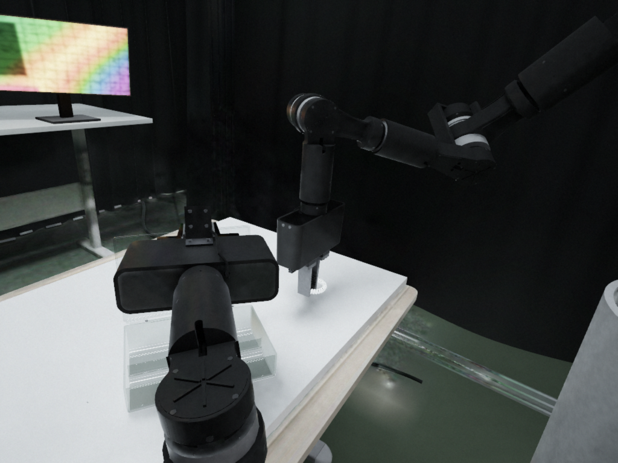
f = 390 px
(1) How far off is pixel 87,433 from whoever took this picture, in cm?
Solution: 43.1 centimeters
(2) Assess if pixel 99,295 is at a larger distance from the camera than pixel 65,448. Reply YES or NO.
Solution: YES
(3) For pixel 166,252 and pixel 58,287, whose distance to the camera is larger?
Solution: pixel 58,287
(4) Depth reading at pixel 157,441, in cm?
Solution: 42.8 centimeters
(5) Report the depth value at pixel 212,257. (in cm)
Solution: 37.0 centimeters
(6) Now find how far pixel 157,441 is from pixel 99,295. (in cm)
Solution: 33.5 centimeters
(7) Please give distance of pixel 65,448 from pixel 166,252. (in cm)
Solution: 24.4 centimeters
